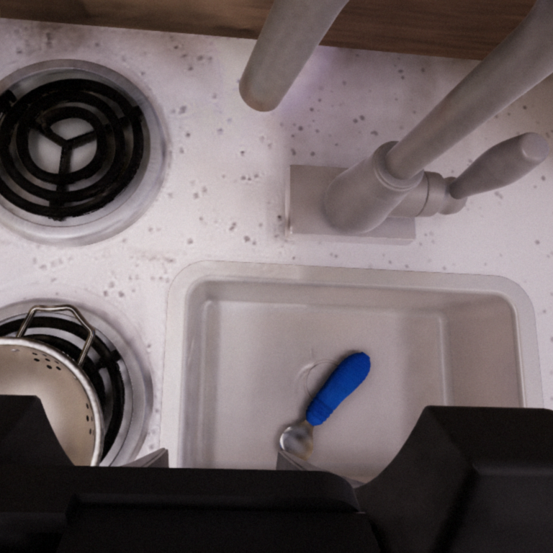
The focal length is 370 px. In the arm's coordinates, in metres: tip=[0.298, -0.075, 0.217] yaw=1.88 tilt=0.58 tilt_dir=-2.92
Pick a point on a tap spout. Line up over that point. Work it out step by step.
Tap spout: at (532, 43)
Where the gripper would land: (211, 395)
Error right in the picture ≈ 0.082 m
Error up in the picture ≈ 0.136 m
Picture right, in the arm's axes = (cos(yaw), sin(yaw)) = (cos(1.88), sin(1.88)) = (-0.304, 0.953)
Picture up, in the arm's axes = (-sin(yaw), cos(yaw)) = (-0.953, -0.304)
Move = error right × picture right + error up × picture up = 0.082 × (-0.304, 0.953) + 0.136 × (-0.953, -0.304) = (-0.155, 0.037) m
Target = tip + move = (0.298, -0.075) + (-0.155, 0.037) = (0.143, -0.038) m
Length of the move = √((-0.155)² + 0.037²) = 0.159 m
Lined up before moving (within 0.02 m)? 0.159 ≥ 0.02, so no
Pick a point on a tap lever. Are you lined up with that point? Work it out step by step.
Tap lever: at (485, 173)
Where the gripper would land: (211, 395)
Error right in the picture ≈ 0.133 m
Error up in the picture ≈ 0.136 m
Picture right, in the arm's axes = (cos(yaw), sin(yaw)) = (cos(1.88), sin(1.88)) = (-0.304, 0.953)
Picture up, in the arm's axes = (-sin(yaw), cos(yaw)) = (-0.953, -0.304)
Move = error right × picture right + error up × picture up = 0.133 × (-0.304, 0.953) + 0.136 × (-0.953, -0.304) = (-0.170, 0.085) m
Target = tip + move = (0.298, -0.075) + (-0.170, 0.085) = (0.128, 0.010) m
Length of the move = √((-0.170)² + 0.085²) = 0.190 m
Lined up (within 0.02 m)? 0.190 ≥ 0.02, so no
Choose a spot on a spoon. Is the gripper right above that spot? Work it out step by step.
Spoon: at (299, 448)
Where the gripper would land: (211, 395)
Error right in the picture ≈ 0.073 m
Error up in the picture ≈ -0.039 m
Picture right, in the arm's axes = (cos(yaw), sin(yaw)) = (cos(1.88), sin(1.88)) = (-0.304, 0.953)
Picture up, in the arm's axes = (-sin(yaw), cos(yaw)) = (-0.953, -0.304)
Move = error right × picture right + error up × picture up = 0.073 × (-0.304, 0.953) + (-0.039) × (-0.953, -0.304) = (0.015, 0.081) m
Target = tip + move = (0.298, -0.075) + (0.015, 0.081) = (0.313, 0.006) m
Length of the move = √(0.015² + 0.081²) = 0.082 m
Lined up (within 0.02 m)? 0.082 ≥ 0.02, so no
